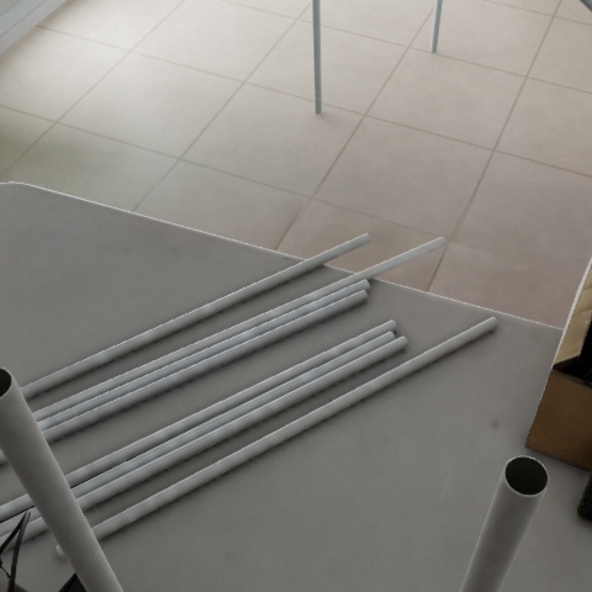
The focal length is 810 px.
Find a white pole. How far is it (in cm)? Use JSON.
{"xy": [519, 484], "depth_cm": 22.2}
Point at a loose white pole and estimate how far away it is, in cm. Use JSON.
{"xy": [47, 411], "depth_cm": 78.4}
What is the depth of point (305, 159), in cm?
214.3
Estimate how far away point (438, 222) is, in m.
2.014
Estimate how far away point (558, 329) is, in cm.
89.5
